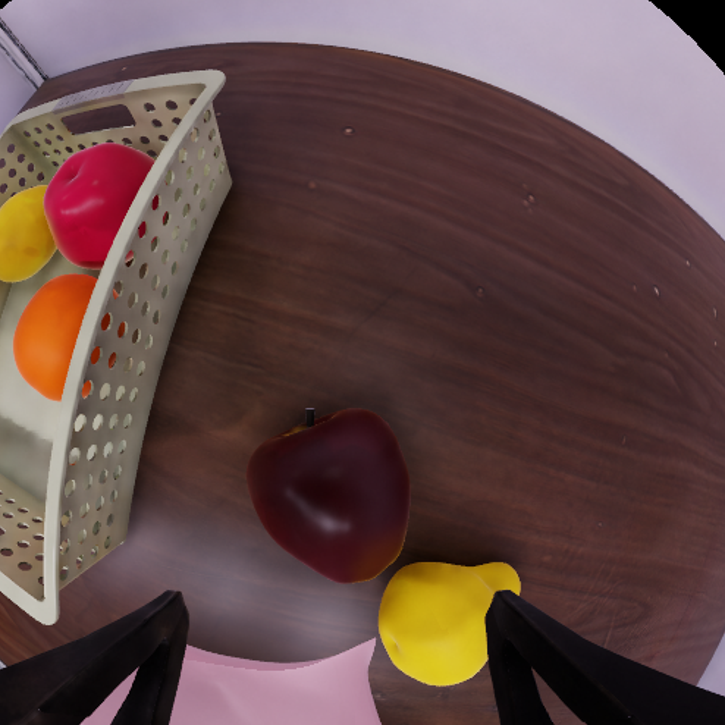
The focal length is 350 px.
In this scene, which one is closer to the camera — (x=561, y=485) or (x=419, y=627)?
(x=419, y=627)

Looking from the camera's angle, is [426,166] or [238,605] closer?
[238,605]

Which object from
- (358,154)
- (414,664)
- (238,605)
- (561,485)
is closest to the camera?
(414,664)

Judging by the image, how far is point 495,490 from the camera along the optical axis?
190 millimetres

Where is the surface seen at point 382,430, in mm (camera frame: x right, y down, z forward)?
(8, 27, 137)

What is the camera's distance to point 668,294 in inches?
9.05

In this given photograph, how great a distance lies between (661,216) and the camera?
248mm

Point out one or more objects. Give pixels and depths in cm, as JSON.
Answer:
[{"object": "dark red apple", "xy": [342, 465], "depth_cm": 11.9}, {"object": "pale green plastic basket", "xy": [74, 477], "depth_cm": 11.2}, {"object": "yellow pear", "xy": [432, 640], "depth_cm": 11.4}]

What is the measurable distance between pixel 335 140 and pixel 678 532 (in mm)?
420

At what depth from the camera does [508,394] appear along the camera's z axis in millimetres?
201

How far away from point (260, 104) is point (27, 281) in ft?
0.786

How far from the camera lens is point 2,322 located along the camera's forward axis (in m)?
0.182

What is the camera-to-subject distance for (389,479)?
0.127 meters

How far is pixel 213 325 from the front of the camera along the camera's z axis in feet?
0.642

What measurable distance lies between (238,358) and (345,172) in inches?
5.72

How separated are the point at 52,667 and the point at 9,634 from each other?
346 mm

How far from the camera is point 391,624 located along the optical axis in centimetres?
13.0

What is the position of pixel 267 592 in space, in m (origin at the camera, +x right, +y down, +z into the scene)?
(-0.054, 0.133, 0.170)
